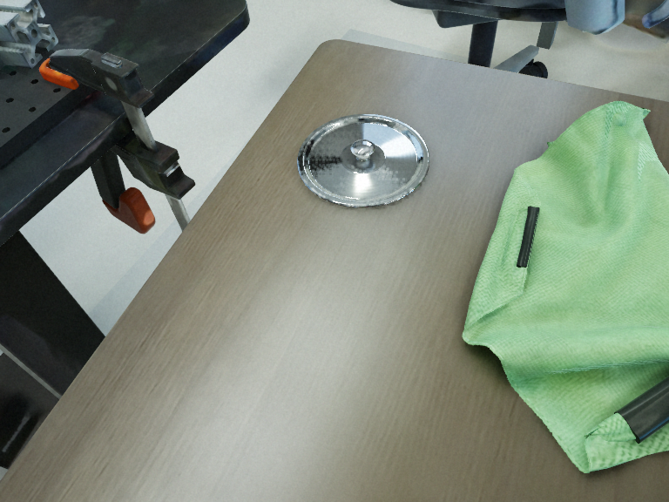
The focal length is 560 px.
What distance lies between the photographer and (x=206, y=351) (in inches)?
12.95

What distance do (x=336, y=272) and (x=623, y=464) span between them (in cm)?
18.7

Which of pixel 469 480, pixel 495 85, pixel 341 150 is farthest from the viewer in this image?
pixel 495 85

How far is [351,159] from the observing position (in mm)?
415

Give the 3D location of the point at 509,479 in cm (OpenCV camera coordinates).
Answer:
(8.6, 11.3, 27.6)

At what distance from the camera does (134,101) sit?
40.2cm

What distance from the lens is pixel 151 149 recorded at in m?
0.451

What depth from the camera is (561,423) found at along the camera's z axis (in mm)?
289

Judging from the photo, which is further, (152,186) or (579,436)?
(152,186)

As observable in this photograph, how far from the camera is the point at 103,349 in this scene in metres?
0.334

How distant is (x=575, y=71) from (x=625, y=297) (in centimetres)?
147.6

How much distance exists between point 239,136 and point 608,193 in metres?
1.264

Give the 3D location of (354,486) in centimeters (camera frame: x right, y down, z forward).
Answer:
(1.0, 11.7, 27.9)

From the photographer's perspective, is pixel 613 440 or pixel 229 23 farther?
pixel 229 23

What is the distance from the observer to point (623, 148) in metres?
0.368

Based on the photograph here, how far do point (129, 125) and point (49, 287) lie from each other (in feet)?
0.632

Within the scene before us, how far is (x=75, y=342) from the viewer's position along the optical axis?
0.590 meters
